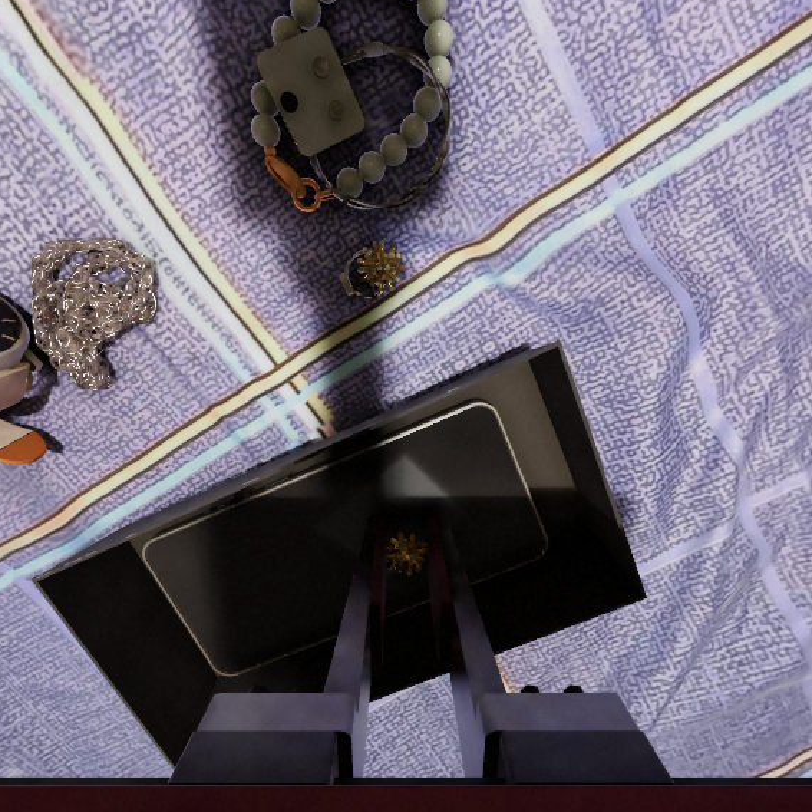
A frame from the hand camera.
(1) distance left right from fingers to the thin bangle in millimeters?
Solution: 13 left
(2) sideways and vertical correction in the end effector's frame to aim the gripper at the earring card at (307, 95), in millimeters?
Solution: 33 left; 156 up
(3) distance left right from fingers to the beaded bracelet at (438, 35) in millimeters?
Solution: 9 right
